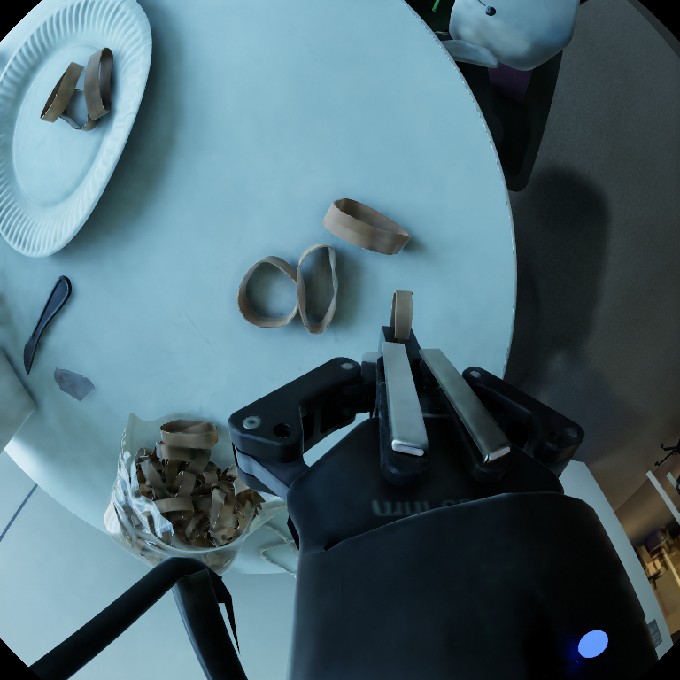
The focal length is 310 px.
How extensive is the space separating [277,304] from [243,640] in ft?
2.833

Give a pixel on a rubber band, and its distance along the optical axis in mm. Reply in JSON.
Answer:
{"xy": [398, 322], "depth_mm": 148}

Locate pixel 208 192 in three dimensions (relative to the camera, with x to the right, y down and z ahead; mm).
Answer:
(-81, -91, 165)

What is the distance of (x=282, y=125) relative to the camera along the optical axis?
0.147 metres

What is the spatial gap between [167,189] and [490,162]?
0.662 feet

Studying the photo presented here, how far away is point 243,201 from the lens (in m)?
0.168

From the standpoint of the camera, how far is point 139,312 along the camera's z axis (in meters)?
0.203

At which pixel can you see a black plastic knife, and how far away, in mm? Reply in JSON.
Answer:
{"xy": [63, 282], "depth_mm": 189}

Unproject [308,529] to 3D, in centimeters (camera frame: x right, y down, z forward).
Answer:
(-0.7, 4.3, 6.2)

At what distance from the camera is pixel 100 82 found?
117 millimetres

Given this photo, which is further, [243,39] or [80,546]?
[80,546]

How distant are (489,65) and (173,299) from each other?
290mm

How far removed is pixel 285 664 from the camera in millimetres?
470

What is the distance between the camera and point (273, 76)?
0.132 m

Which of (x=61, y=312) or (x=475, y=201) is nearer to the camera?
(x=475, y=201)

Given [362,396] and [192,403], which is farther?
[192,403]

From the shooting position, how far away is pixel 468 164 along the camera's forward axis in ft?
0.502

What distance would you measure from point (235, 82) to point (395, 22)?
0.102 m

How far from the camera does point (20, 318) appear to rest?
8.21 inches
